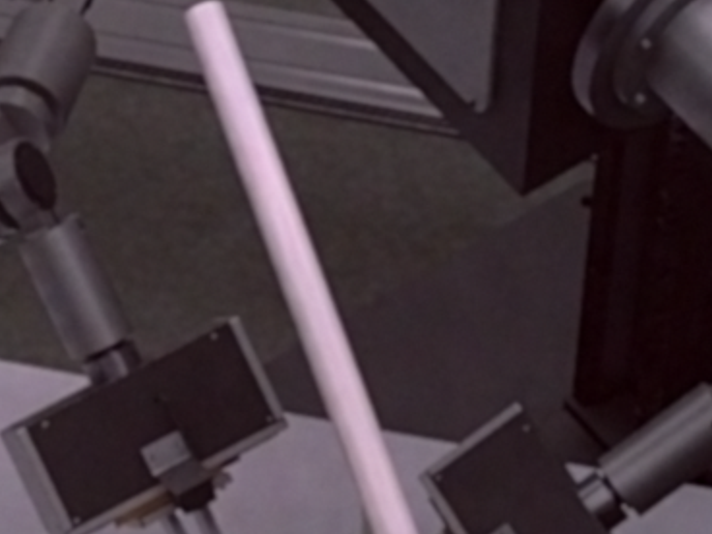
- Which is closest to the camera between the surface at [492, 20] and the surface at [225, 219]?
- It looks like the surface at [492, 20] is nearer.
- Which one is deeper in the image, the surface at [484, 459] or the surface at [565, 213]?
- The surface at [565, 213] is further.
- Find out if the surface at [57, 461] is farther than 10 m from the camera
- no
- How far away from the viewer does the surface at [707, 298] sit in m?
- Estimated at 5.00 m.
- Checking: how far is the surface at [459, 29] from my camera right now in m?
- 4.50 m or so.
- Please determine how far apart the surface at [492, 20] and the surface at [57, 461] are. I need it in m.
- Somewhere around 0.40 m.
